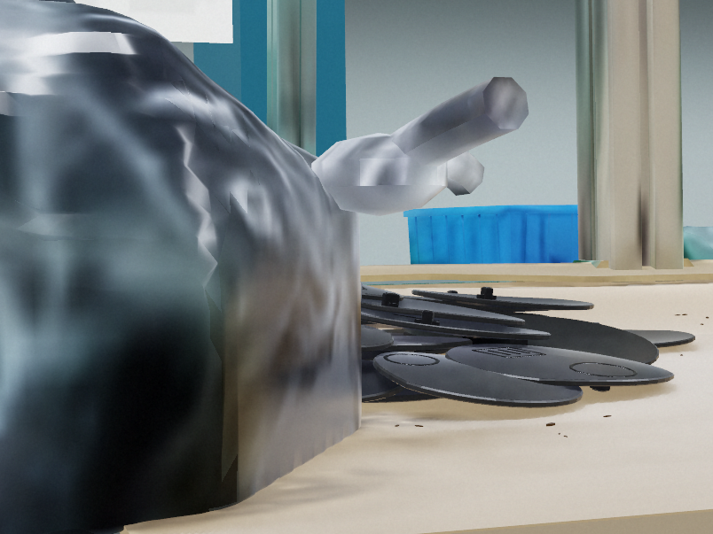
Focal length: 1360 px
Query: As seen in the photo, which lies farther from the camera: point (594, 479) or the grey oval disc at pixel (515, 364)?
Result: Of point (594, 479) and the grey oval disc at pixel (515, 364), the more distant from the viewpoint is the grey oval disc at pixel (515, 364).
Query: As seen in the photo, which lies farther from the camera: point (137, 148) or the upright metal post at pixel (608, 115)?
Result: Of point (137, 148) and the upright metal post at pixel (608, 115), the more distant from the viewpoint is the upright metal post at pixel (608, 115).
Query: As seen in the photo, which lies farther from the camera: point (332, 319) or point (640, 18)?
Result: Of point (332, 319) and point (640, 18), the more distant from the viewpoint is point (640, 18).
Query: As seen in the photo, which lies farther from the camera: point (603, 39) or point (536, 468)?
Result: Of point (603, 39) and point (536, 468), the more distant from the viewpoint is point (603, 39).
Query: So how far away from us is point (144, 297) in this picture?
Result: In this image, the depth of point (144, 297) is roughly 20.9 cm.
